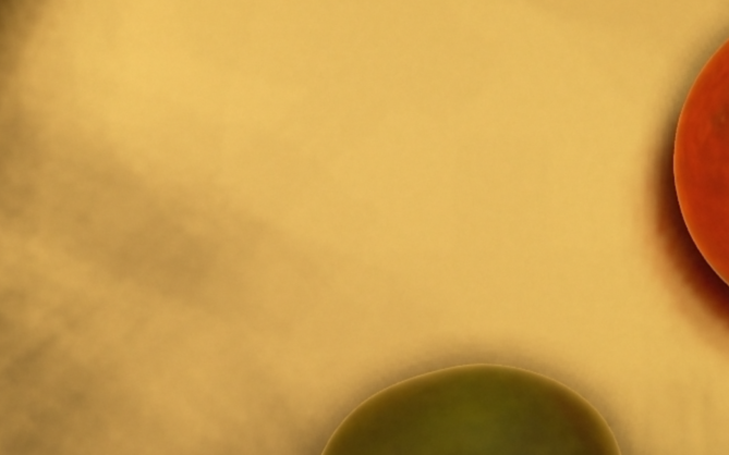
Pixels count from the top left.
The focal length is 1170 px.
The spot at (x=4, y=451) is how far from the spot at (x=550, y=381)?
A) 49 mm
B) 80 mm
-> B
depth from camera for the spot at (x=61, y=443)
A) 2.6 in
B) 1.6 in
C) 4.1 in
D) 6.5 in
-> D
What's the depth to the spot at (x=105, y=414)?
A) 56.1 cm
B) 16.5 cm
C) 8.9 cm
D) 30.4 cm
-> B
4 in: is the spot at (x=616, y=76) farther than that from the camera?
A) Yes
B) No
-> A
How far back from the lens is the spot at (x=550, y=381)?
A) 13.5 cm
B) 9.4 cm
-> A
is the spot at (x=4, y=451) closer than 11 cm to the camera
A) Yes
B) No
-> B
